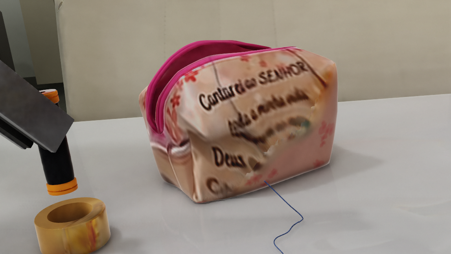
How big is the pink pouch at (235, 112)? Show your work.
True size ~ 13.5 cm
Opposite edges: (148, 137), (338, 84)
Apparent size = sqrt((338 - 148)**2 + (137 - 84)**2) = 197 px
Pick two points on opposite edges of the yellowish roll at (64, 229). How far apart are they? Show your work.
True size ~ 4.3 cm
Opposite edges: (37, 236), (108, 220)
Apparent size = sqrt((108 - 37)**2 + (236 - 220)**2) = 73 px
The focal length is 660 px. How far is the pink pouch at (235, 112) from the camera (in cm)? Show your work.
Depth = focal length * true size / apparent size = 660 * 13.5 / 197 = 45.2 cm
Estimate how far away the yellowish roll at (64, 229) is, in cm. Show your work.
Depth = focal length * true size / apparent size = 660 * 4.3 / 73 = 38.9 cm
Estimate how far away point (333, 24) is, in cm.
68.0
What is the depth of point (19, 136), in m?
0.372
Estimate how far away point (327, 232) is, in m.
0.387
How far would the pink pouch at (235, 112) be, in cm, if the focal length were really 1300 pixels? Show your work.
Depth = focal length * true size / apparent size = 1300 * 13.5 / 197 = 89.1 cm
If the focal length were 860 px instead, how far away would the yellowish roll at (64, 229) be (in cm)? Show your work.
Depth = focal length * true size / apparent size = 860 * 4.3 / 73 = 50.7 cm
